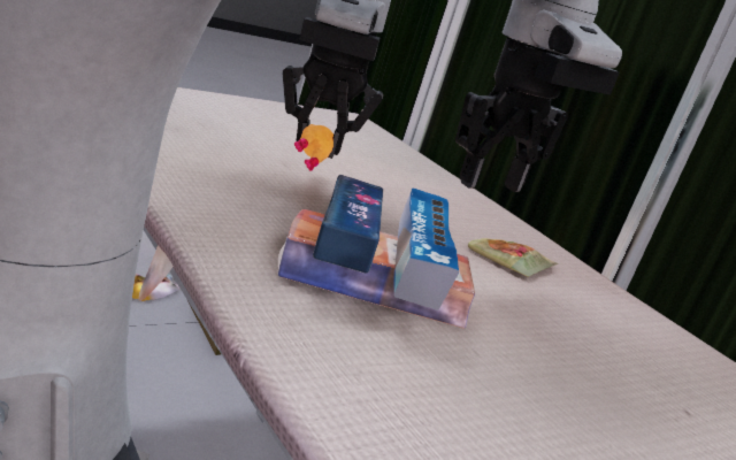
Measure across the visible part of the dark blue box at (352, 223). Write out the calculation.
True size ≈ 5.5 cm
Opposite edges: (324, 215), (379, 232)
Size in pixels = sqrt((379 - 324)^2 + (232 - 215)^2) = 58 px
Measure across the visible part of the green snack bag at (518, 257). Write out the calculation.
True size ≈ 9.8 cm
Opposite edges: (475, 239), (545, 269)
Size in pixels = sqrt((545 - 475)^2 + (269 - 239)^2) = 76 px
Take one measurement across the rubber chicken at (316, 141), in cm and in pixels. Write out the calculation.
True size ≈ 4.7 cm
Opposite edges: (304, 152), (331, 129)
Size in pixels = sqrt((331 - 304)^2 + (152 - 129)^2) = 35 px
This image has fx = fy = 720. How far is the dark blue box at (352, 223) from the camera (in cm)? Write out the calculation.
Depth = focal length * true size / size in pixels = 720 * 5.5 / 58 = 68.3 cm
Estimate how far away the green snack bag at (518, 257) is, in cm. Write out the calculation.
Depth = focal length * true size / size in pixels = 720 * 9.8 / 76 = 92.8 cm
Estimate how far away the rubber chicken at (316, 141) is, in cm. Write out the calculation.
Depth = focal length * true size / size in pixels = 720 * 4.7 / 35 = 96.7 cm
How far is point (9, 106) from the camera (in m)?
0.311
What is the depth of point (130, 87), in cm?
32.2
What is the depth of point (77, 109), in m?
0.317
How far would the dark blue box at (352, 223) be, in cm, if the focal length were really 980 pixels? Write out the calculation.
Depth = focal length * true size / size in pixels = 980 * 5.5 / 58 = 92.9 cm
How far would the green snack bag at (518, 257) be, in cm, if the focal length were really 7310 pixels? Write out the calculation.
Depth = focal length * true size / size in pixels = 7310 * 9.8 / 76 = 942.6 cm
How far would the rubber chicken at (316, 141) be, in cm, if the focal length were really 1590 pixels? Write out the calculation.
Depth = focal length * true size / size in pixels = 1590 * 4.7 / 35 = 213.5 cm
